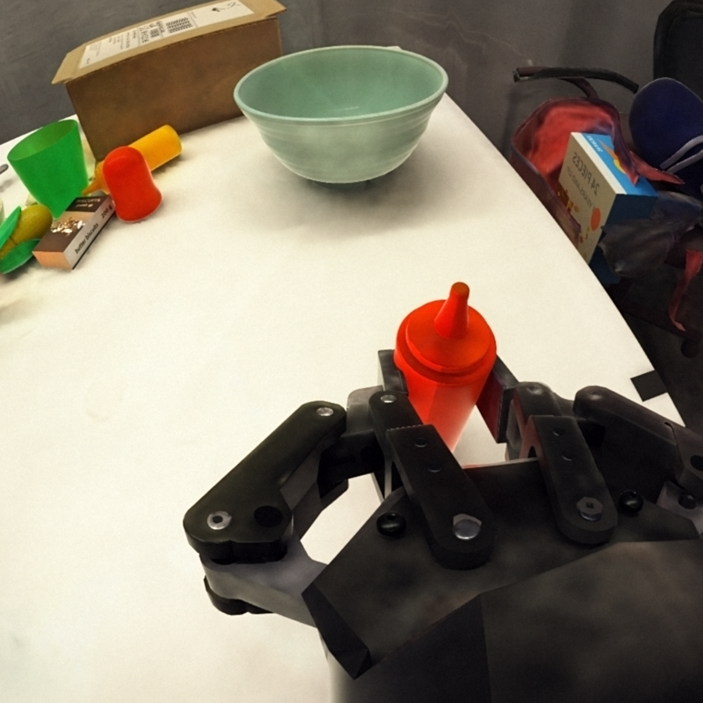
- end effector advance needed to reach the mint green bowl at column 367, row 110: 28.3 cm
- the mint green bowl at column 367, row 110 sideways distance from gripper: Left by 1.6 cm
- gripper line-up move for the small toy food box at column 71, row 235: Left by 26.8 cm, up by 3.5 cm
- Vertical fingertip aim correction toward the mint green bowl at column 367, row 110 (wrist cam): Up
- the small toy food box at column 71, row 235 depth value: 32.4 cm
